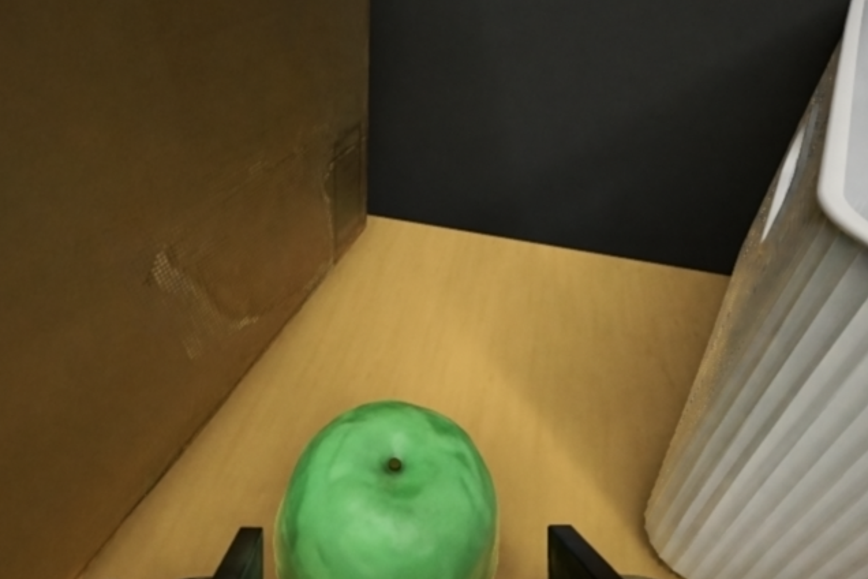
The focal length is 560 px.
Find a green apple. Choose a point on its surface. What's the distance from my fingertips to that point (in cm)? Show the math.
Where the fingertips would meet: pixel (401, 543), depth ≈ 18.0 cm
Green apple: pixel (407, 508), depth ≈ 16.7 cm
Ahead = object depth − fingertip depth = 16.7 − 18.0 = -1.3 cm
Right of the fingertips ≈ 0.1 cm
Down from the fingertips ≈ -1.6 cm
Straight-line distance = √(ahead² + right² + down²) = √((-1.3)² + 0.1² + (-1.6)²) = 2.1 cm
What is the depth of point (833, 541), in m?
0.164
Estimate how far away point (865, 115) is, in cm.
32.0
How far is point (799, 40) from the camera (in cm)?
32.2
